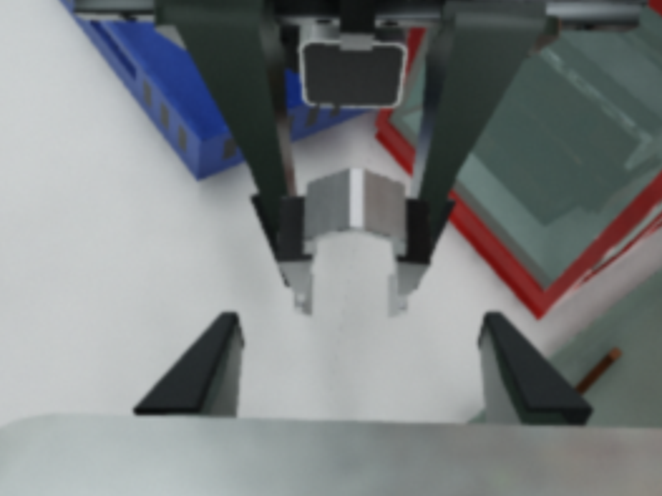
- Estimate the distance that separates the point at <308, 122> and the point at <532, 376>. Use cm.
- 28.6 cm
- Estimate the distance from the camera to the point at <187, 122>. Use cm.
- 32.5 cm
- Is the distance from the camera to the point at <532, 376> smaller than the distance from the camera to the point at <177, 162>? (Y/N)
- Y
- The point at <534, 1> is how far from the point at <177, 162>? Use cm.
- 23.8 cm
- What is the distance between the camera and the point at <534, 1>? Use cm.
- 17.1 cm
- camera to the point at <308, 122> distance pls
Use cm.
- 37.3 cm
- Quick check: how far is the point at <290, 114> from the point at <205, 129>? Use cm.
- 5.5 cm
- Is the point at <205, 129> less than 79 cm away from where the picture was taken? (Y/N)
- Y
